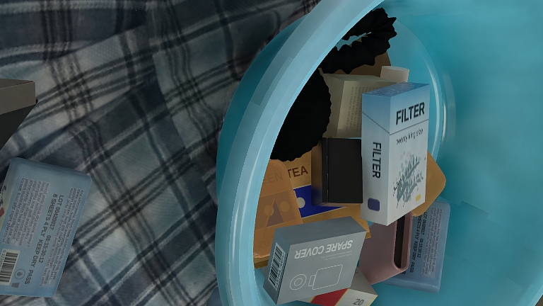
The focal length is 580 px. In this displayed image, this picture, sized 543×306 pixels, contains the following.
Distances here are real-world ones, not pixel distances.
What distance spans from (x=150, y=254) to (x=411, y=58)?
0.843 ft

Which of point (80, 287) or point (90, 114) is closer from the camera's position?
point (90, 114)

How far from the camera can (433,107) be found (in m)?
0.502

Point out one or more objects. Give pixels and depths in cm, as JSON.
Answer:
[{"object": "blue tissue pack", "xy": [45, 244], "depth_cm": 32.8}, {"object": "grey box", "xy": [328, 250], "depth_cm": 37.3}, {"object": "black small box", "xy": [346, 188], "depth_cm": 38.5}]

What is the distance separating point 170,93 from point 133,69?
3.1 centimetres

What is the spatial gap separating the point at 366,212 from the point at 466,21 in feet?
0.516

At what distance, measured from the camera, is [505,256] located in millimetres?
467

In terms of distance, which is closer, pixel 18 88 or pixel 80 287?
pixel 18 88

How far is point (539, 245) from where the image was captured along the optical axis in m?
0.456

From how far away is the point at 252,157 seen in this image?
11.07 inches

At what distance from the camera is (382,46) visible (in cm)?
40.2

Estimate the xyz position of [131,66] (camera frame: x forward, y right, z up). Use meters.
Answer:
(0.357, -0.086, 0.053)

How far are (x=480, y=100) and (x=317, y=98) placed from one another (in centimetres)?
18.5

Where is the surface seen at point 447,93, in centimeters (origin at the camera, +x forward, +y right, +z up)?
(49.7, 15.1, 5.0)

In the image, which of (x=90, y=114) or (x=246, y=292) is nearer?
(x=246, y=292)

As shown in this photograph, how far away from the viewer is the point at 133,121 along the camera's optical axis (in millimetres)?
367

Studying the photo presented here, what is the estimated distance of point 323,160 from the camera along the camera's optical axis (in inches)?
15.16

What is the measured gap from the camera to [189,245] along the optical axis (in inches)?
16.36
